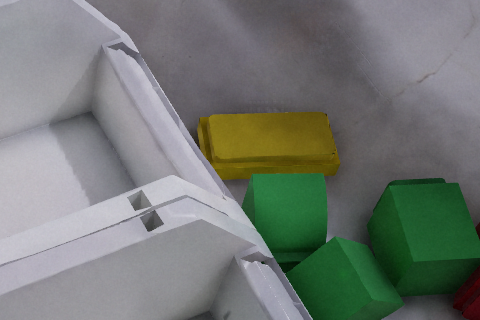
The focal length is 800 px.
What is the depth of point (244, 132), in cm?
38.2
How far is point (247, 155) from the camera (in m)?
0.38
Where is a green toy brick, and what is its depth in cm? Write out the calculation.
Pixel: (421, 255)
Edge pixels: (402, 180), (444, 293)
Span in the image = sqrt((444 - 402)^2 + (293 - 180)^2) = 121 px
Physical span: about 5.4 cm
Distance from the camera = focal length * physical span / span in the image = 800 * 5.4 / 121 = 35.7 cm
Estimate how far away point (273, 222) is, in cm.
34.4
